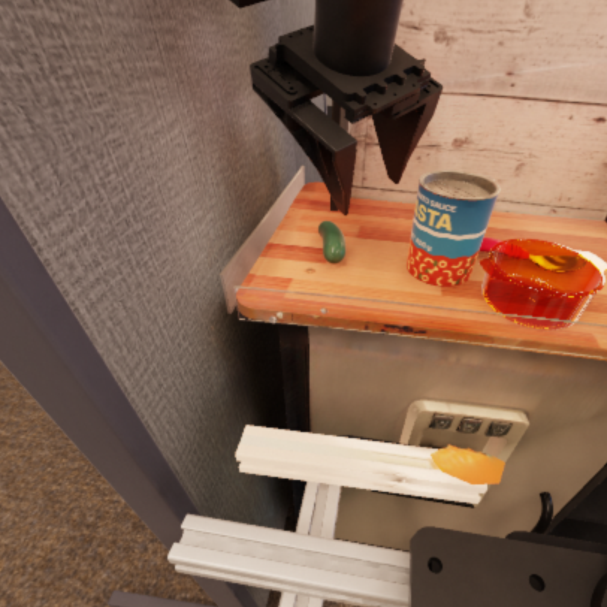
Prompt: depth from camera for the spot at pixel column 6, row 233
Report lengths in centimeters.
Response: 16.5

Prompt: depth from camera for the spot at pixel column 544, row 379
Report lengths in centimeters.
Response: 30.1

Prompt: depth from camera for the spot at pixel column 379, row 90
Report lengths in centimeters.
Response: 26.8

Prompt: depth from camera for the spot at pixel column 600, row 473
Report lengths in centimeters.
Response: 35.7

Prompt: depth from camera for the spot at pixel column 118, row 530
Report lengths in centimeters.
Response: 66.9

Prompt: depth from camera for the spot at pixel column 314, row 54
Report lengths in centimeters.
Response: 28.0

